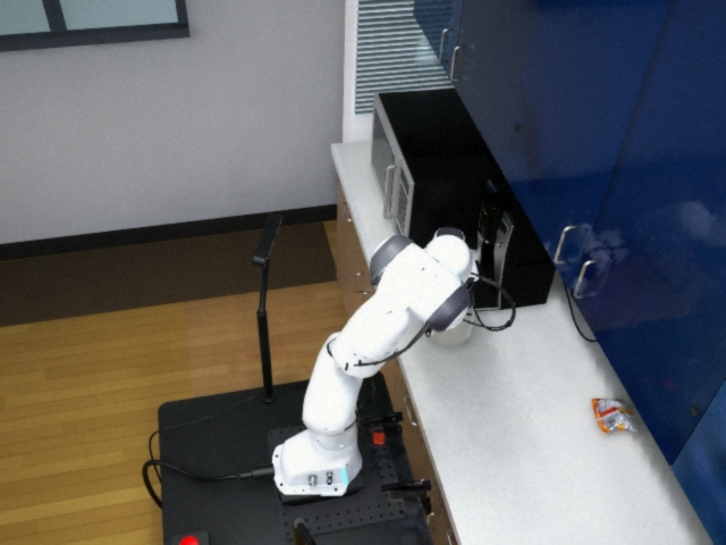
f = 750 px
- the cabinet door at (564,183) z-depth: 1.61 m
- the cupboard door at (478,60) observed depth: 2.01 m
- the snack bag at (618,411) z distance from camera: 2.06 m
